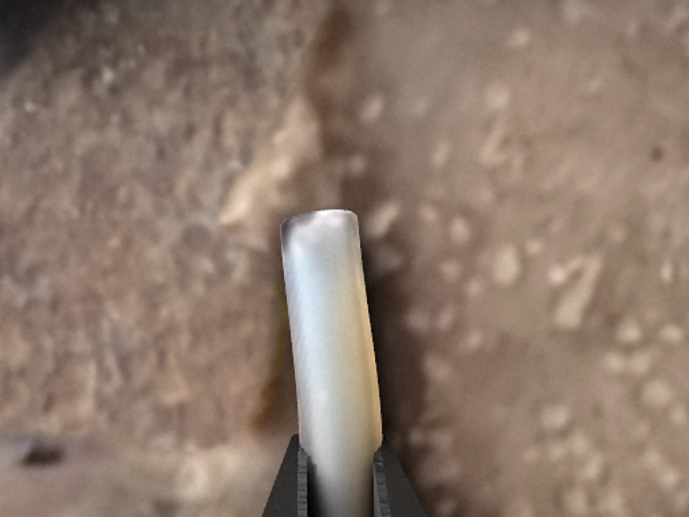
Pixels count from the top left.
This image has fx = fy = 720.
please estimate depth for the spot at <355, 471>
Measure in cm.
About 10.2 centimetres.

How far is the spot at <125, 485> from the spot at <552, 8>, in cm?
About 10.5 centimetres.

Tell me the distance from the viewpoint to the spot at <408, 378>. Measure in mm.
About 115 millimetres.

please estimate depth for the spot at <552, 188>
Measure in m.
About 0.121 metres.

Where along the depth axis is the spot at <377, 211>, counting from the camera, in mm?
About 119 millimetres.

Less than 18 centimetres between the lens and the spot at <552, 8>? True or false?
True.

